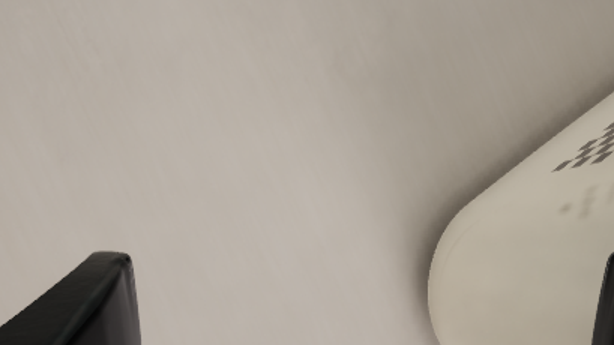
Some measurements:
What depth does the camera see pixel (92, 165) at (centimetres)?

31.2 centimetres.

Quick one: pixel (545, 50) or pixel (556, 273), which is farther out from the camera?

Pixel (545, 50).

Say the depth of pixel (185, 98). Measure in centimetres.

32.0 centimetres.

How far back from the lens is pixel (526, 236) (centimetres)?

25.5 centimetres.

